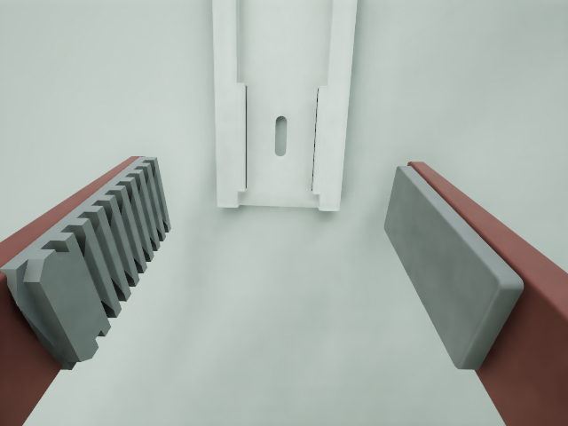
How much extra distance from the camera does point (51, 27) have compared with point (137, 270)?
2.8 centimeters.
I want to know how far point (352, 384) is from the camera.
12.6 centimeters.
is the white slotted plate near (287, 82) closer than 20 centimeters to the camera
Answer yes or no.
Yes.
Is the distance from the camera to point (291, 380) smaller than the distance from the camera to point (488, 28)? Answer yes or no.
No.
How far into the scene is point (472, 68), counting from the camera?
9.5 centimeters.
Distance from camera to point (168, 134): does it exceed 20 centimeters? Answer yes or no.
No.
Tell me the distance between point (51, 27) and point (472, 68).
13.2 centimeters.
